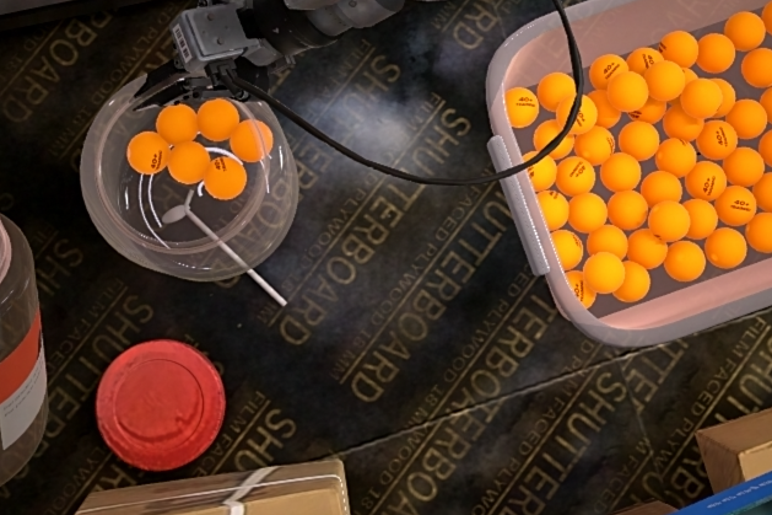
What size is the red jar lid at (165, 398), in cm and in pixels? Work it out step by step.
Real size ≈ 12.9 cm
Edges: (113, 451), (206, 357)
Size in the image = √((206 − 113)² + (451 − 357)²) = 132 px
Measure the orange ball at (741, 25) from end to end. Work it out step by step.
Real size ≈ 4.2 cm
Edges: (732, 14), (758, 46)
Size in the image = √((758 − 732)² + (46 − 14)²) = 41 px
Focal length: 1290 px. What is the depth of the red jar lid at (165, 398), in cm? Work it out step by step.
Depth = focal length × real size / size in the image = 1290 × 12.9 / 132 = 126.1 cm
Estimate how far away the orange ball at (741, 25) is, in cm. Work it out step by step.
Depth = focal length × real size / size in the image = 1290 × 4.2 / 41 = 132.1 cm
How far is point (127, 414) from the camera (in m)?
1.29
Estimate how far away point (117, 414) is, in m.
1.29
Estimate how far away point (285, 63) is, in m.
1.00
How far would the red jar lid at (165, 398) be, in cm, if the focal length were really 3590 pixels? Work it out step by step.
Depth = focal length × real size / size in the image = 3590 × 12.9 / 132 = 350.8 cm
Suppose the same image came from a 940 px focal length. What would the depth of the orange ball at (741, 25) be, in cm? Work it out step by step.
Depth = focal length × real size / size in the image = 940 × 4.2 / 41 = 96.3 cm
